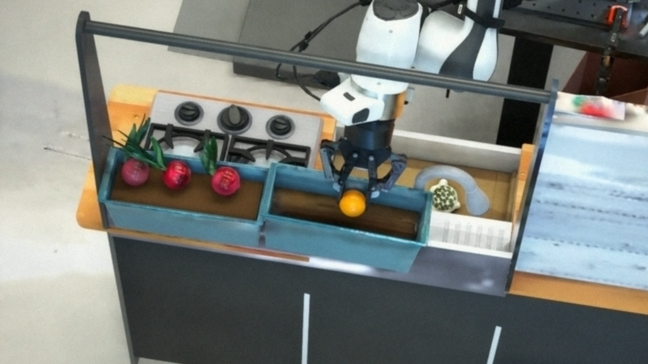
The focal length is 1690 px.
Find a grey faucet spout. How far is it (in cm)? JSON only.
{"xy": [475, 200], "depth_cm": 267.4}
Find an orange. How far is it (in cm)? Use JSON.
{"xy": [355, 199], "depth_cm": 263.3}
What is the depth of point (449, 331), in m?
2.97
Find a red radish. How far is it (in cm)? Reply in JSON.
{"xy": [179, 176], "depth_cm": 265.5}
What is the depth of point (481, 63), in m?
2.50
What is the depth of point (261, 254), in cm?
280.4
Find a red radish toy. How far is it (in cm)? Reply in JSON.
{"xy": [229, 177], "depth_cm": 264.9}
